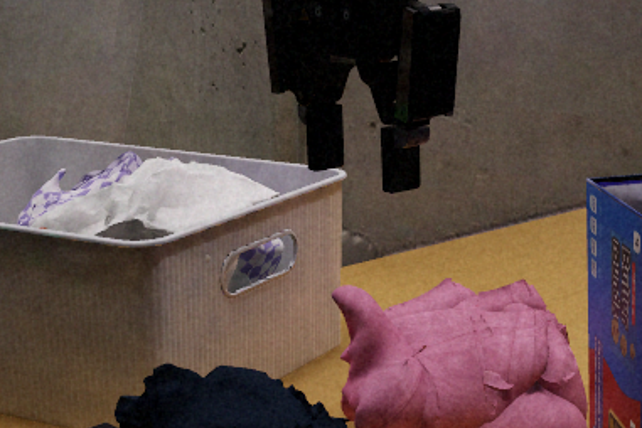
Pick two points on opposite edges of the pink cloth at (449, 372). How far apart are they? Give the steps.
Physical span ≈ 17.2 cm
Edge pixels: (348, 372), (579, 372)
Span in the image = 579 - 348 = 231 px
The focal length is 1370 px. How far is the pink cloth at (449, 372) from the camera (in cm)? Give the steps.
Depth = focal length · physical span / span in the image = 1370 · 17.2 / 231 = 102.0 cm
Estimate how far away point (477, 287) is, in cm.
145.1
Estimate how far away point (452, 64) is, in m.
0.722
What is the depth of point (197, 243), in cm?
104.0
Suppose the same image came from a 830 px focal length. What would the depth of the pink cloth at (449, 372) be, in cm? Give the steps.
Depth = focal length · physical span / span in the image = 830 · 17.2 / 231 = 61.8 cm
